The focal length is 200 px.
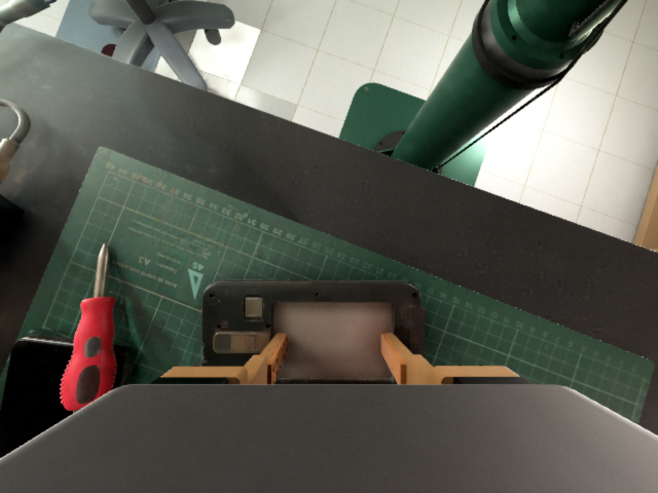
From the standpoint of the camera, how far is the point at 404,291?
0.126m

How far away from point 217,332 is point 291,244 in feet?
0.238

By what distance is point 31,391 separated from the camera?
133 mm

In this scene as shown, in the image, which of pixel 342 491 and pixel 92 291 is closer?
pixel 342 491

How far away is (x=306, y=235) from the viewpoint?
0.482ft

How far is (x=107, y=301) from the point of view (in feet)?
0.430

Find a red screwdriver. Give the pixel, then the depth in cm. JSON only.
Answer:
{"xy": [94, 367], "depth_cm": 11.8}

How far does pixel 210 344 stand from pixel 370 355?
4.00 inches

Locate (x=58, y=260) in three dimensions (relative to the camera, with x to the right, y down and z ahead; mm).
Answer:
(-196, 10, 144)

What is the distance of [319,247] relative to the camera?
14.7 centimetres

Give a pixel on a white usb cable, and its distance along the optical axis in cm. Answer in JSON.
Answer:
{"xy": [24, 128], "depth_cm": 13.8}

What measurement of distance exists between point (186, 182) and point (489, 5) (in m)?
0.413

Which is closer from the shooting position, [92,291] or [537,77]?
[92,291]

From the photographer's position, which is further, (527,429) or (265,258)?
(265,258)

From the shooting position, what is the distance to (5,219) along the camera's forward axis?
0.457 feet

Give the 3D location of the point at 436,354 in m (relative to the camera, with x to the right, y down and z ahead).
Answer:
(0.079, 0.079, 0.146)

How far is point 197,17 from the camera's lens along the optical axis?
816 mm

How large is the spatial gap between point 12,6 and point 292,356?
1.009ft

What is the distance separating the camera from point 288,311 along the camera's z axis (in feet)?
0.423
